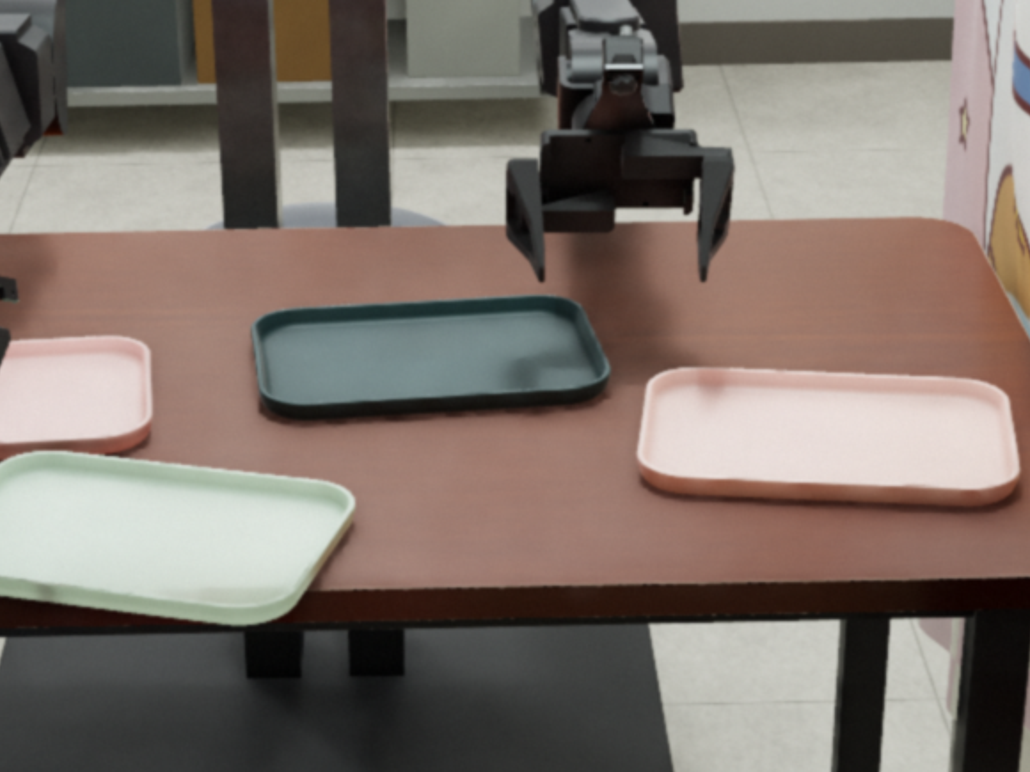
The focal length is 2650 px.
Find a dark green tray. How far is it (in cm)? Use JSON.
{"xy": [325, 386], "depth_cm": 178.9}
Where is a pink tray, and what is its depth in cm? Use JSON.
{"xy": [869, 417], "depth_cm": 173.2}
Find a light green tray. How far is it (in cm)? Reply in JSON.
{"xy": [192, 529], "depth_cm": 160.2}
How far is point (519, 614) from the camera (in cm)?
154.7
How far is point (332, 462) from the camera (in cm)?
168.9
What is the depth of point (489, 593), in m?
1.540
